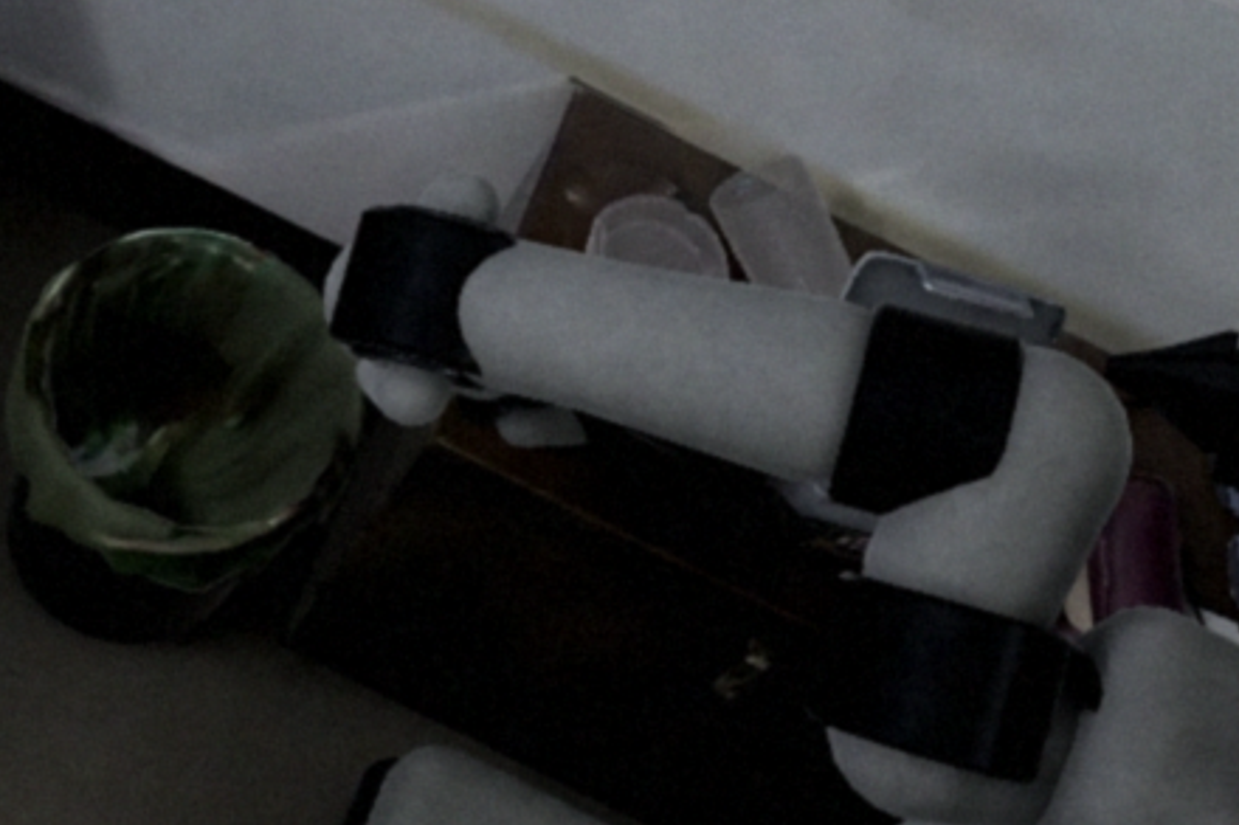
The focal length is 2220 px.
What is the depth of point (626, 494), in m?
1.411
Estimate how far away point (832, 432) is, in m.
0.904
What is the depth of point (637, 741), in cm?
164.4
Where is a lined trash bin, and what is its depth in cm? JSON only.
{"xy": [198, 440], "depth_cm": 174.3}
